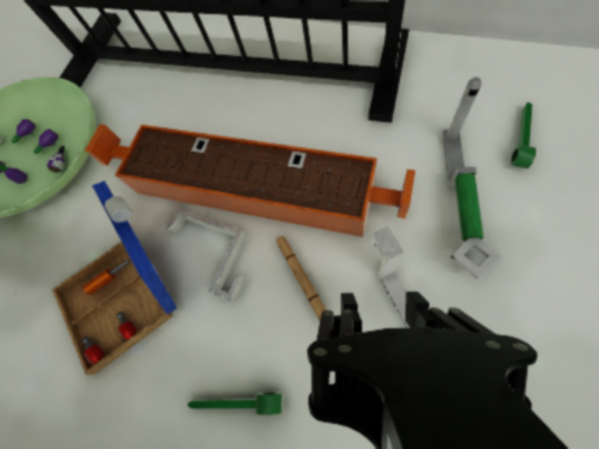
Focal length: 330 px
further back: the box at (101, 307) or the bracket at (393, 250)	The box
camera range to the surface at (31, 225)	384 millimeters
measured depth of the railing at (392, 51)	327 millimeters
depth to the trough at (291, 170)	317 millimeters
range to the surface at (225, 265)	314 millimeters
